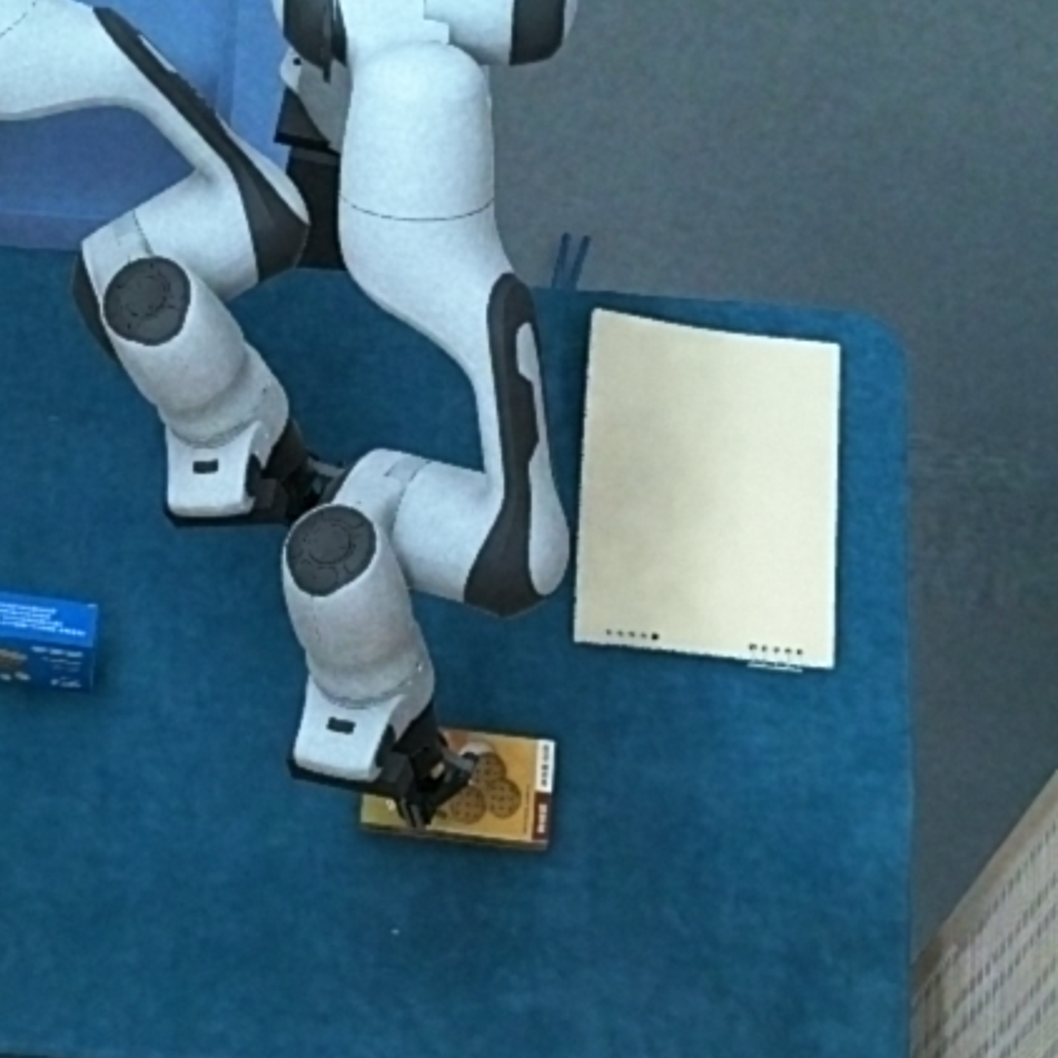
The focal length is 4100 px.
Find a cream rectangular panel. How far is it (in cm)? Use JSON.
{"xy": [688, 487], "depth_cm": 344.2}
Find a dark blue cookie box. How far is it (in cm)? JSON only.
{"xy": [31, 643], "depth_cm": 324.5}
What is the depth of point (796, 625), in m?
3.397
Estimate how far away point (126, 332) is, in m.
2.991
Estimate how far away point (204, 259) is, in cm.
306.1
